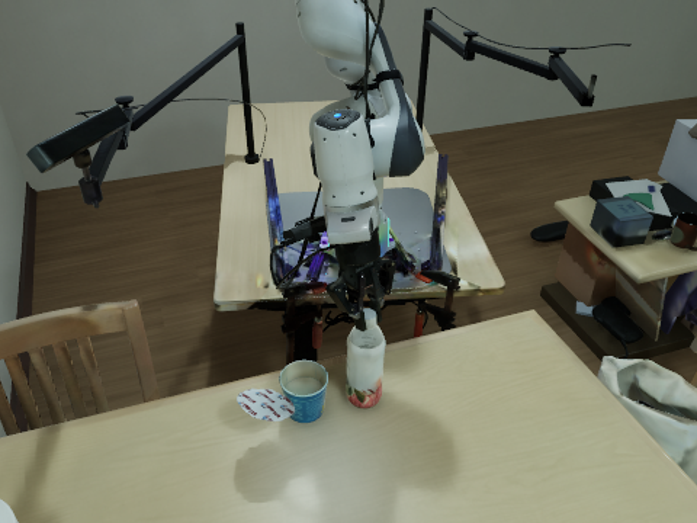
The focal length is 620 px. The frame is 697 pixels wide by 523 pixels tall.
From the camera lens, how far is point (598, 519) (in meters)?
0.985

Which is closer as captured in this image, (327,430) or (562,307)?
(327,430)

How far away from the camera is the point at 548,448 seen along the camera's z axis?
109.1 centimetres

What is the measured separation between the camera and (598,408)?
3.820 feet

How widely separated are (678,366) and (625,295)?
1.014 feet

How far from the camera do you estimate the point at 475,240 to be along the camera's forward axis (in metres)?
1.641

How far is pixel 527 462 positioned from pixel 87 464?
751mm

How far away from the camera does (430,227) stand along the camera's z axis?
1.667m

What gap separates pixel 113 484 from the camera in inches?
39.75

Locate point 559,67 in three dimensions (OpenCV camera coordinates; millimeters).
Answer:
(437, -402, 1309)

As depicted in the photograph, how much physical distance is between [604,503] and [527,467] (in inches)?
4.87

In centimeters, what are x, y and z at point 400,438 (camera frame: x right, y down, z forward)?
(9.0, 31.2, 110.1)

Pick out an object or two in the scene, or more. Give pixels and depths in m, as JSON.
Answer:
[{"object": "reddish-brown mug", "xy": [680, 238], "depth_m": 2.119}, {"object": "bottle", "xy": [369, 395], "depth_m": 1.129}]

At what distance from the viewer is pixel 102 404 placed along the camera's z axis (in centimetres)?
131.6

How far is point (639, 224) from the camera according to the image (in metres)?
2.105

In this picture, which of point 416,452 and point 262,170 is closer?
point 416,452

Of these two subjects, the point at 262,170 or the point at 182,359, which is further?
the point at 182,359

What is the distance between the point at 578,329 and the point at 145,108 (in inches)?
71.88
